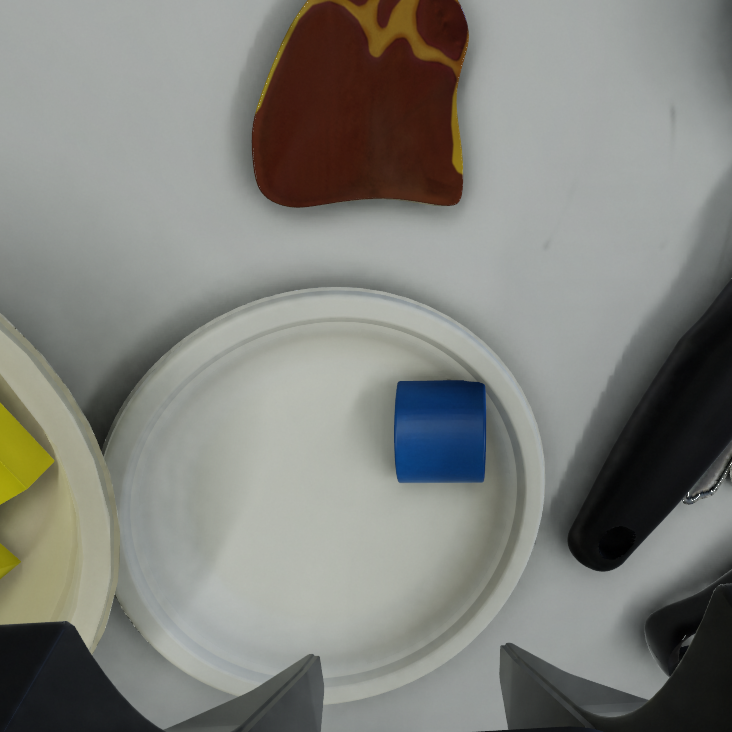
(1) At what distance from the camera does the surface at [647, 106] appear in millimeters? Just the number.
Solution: 224
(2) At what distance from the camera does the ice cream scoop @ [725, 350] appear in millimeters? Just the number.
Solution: 223
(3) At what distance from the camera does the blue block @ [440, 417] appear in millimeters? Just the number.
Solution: 217
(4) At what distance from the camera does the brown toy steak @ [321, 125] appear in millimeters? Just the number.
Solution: 200
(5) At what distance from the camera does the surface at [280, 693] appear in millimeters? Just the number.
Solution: 117
